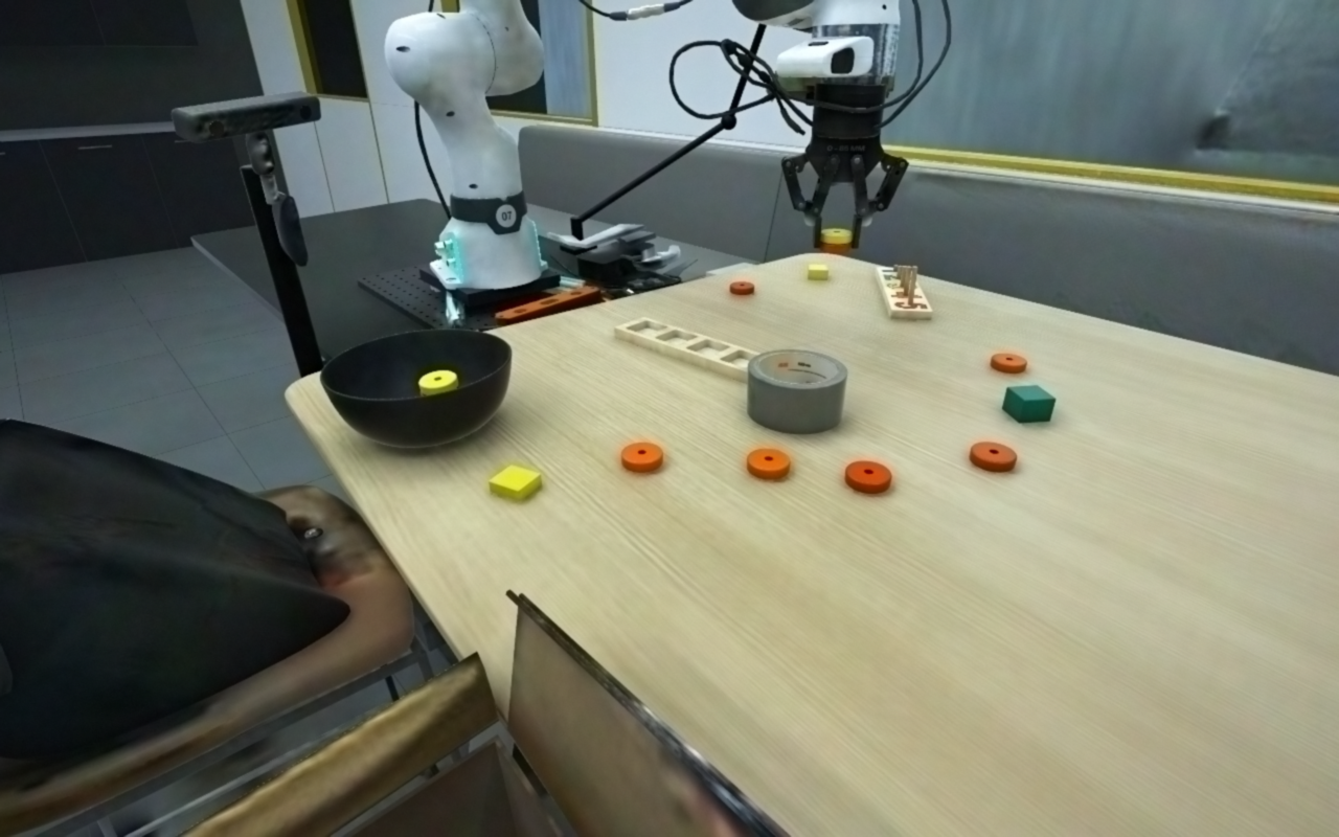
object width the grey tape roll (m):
0.09
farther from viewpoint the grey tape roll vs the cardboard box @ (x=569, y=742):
grey tape roll
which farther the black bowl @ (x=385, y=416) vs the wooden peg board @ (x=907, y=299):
wooden peg board
